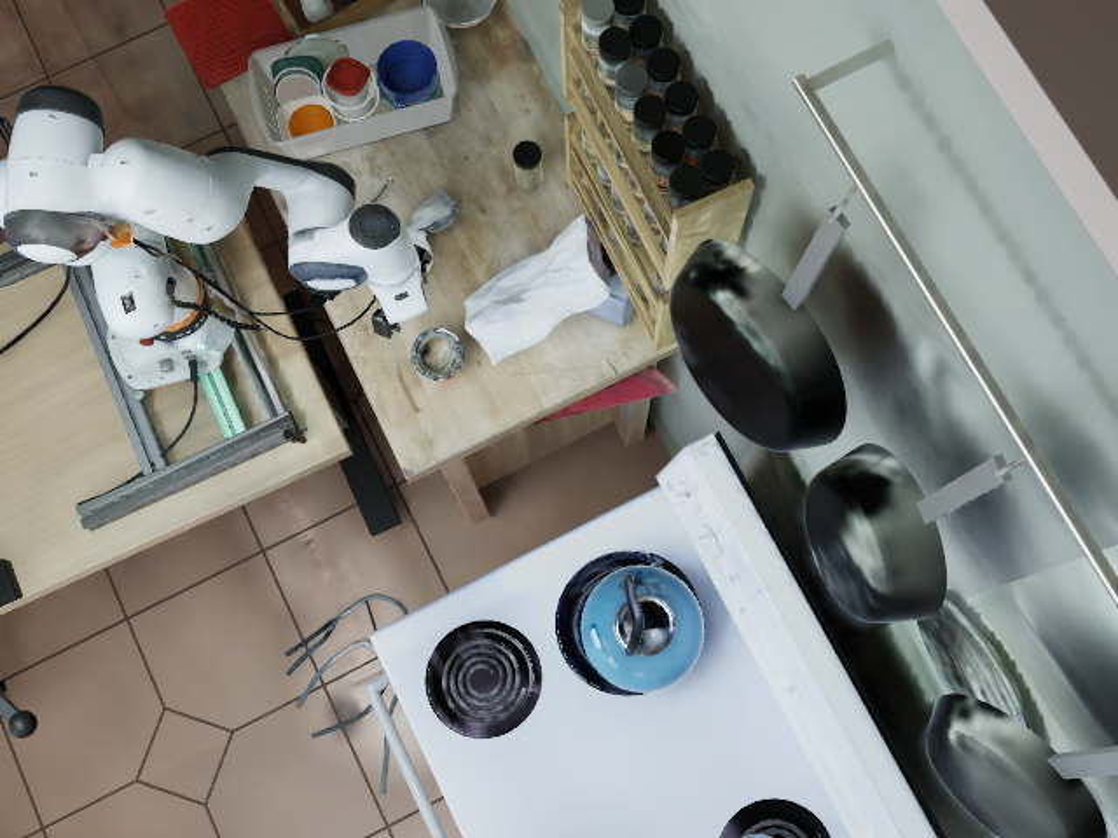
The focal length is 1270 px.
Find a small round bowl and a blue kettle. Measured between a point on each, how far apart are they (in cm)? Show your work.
Small round bowl: pixel (441, 362), depth ~ 214.8 cm
Blue kettle: pixel (615, 659), depth ~ 194.9 cm
Gap across the image ~ 54.5 cm
Depth gap = 214.8 - 194.9 = 19.9 cm
Total distance = sqrt(gap across the image**2 + depth gap**2) = sqrt(54.5**2 + 19.9**2) = 58.0 cm
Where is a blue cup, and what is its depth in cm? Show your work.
Location: (416, 70)
Edge pixels: (382, 85), (436, 58)
Span in pixels = sqrt((436 - 382)**2 + (85 - 58)**2) = 60 px
Actual span ~ 10.9 cm
Depth = focal length * actual span / span in pixels = 1270 * 10.9 / 60 = 230.7 cm
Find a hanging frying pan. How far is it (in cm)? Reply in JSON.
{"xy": [725, 325], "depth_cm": 132.6}
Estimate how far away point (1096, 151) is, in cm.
82.2
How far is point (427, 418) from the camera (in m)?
2.158
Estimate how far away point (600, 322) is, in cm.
219.2
